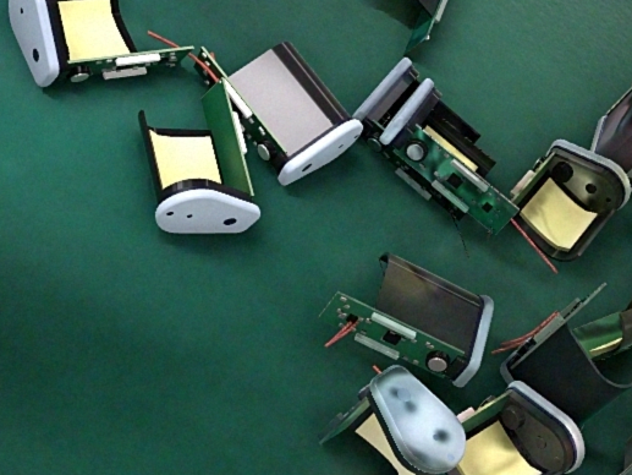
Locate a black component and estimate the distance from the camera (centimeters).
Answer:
(417, 296), 53.6 centimeters

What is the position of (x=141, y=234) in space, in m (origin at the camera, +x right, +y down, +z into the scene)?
(-0.057, -0.001, 0.530)

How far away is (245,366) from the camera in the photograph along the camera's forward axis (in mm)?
521

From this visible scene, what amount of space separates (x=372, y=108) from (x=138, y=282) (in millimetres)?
116

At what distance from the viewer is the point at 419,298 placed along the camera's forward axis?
53.6 cm

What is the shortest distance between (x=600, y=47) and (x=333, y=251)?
0.184 m

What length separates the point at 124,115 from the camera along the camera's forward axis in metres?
0.552

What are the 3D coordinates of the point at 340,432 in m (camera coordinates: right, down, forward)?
(0.008, 0.063, 0.523)

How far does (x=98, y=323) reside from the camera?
50.6 cm

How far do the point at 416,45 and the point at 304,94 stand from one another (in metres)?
0.072

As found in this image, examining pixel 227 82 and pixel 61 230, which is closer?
pixel 61 230

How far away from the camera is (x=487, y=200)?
1.880ft

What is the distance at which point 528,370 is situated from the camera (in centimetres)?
55.2

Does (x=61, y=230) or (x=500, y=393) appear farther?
(x=500, y=393)

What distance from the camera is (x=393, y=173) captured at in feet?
1.936

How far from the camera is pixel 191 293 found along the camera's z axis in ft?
1.727

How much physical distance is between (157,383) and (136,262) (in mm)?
43

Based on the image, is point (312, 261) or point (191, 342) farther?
point (312, 261)
